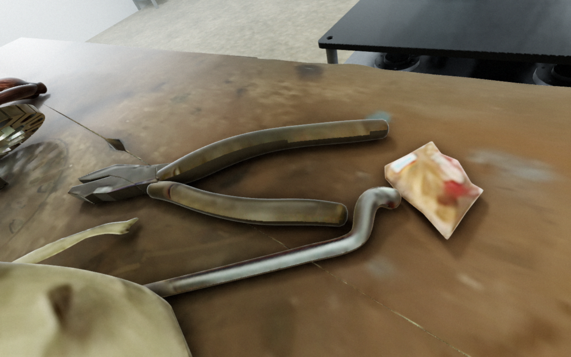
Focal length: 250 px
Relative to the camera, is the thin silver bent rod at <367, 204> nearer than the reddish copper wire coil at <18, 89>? Yes
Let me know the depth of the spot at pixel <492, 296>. 9.1 cm, roughly.
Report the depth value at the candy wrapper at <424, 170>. Maybe 12.4 cm.
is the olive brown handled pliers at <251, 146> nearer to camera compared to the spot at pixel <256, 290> No
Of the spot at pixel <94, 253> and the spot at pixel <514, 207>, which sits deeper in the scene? Farther: the spot at pixel <94, 253>
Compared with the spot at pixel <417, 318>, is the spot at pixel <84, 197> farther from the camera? Yes
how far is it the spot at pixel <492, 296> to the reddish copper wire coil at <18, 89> ~50.5 cm
